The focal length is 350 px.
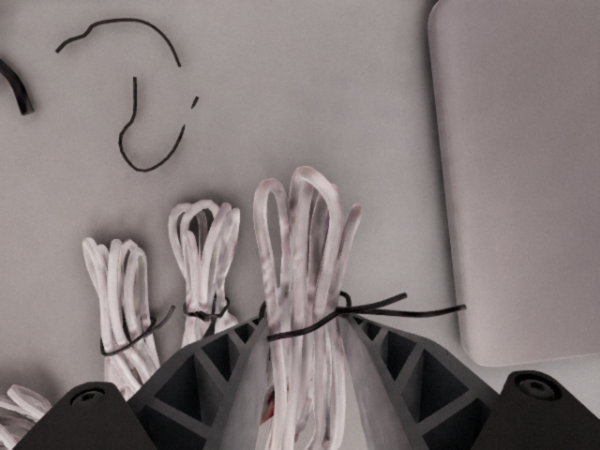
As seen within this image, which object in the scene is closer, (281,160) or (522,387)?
(522,387)

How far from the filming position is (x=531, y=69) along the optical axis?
12.4cm

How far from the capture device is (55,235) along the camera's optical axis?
0.500ft

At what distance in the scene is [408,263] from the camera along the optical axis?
152 millimetres

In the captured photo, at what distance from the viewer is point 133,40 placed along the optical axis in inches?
5.34

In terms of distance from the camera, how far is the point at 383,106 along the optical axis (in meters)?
0.138

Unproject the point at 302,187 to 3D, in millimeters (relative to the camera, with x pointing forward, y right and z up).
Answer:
(94, 1, 10)

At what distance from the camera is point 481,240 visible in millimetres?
137

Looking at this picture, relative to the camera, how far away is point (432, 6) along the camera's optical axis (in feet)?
0.429

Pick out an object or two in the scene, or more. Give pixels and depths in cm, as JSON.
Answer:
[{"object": "tied cable", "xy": [116, 290], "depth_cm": 13.6}]

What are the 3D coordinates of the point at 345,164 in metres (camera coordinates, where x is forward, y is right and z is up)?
(0.143, 0.019, 0.025)

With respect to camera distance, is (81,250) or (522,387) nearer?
(522,387)

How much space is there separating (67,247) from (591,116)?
8.48 inches

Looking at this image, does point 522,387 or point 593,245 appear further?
point 593,245

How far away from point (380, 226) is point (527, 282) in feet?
0.203

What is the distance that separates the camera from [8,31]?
13.6 cm

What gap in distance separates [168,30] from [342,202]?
0.096 meters

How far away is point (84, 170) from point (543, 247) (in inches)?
7.42
